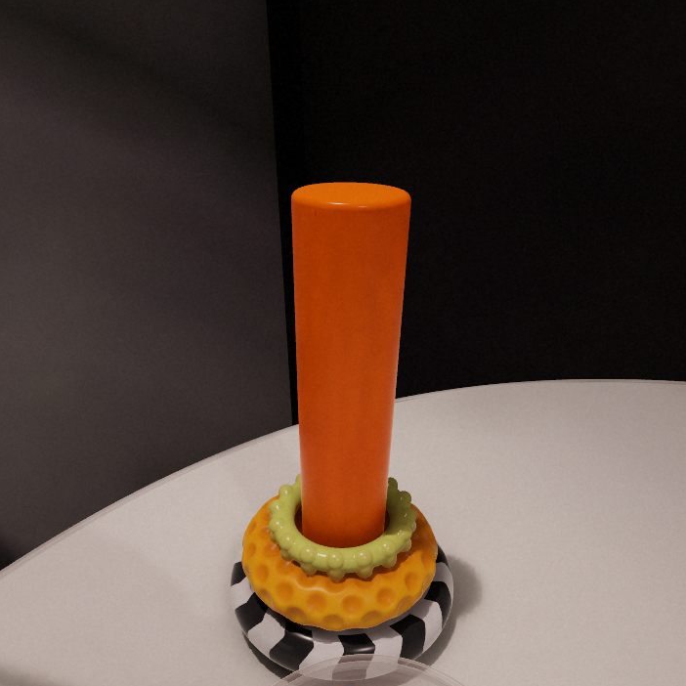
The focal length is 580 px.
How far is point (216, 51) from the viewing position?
151.4 centimetres

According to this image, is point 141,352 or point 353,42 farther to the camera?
point 141,352

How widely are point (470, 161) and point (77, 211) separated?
0.908 meters

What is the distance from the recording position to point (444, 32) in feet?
4.194

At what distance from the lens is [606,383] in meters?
0.487

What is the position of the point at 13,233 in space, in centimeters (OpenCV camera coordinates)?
(-73.7, -24.0, 132.5)

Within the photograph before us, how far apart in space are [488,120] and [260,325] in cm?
89.9

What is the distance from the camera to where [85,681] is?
23.5 centimetres

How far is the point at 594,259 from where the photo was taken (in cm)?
112.4

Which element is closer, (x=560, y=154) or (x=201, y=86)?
(x=560, y=154)

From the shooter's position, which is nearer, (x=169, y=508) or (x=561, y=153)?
(x=169, y=508)

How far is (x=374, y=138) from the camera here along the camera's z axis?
1509 mm

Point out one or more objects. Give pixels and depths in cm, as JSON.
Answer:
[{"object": "light green ring", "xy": [342, 563], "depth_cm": 22.4}, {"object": "orange rod", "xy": [329, 260], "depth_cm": 19.0}]

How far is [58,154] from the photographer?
4.412 ft

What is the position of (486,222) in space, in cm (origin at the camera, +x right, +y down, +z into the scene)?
(31.3, -25.8, 130.1)

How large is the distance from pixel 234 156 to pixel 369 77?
41.0cm

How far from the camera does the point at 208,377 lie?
1753mm

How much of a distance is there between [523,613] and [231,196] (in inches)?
60.06
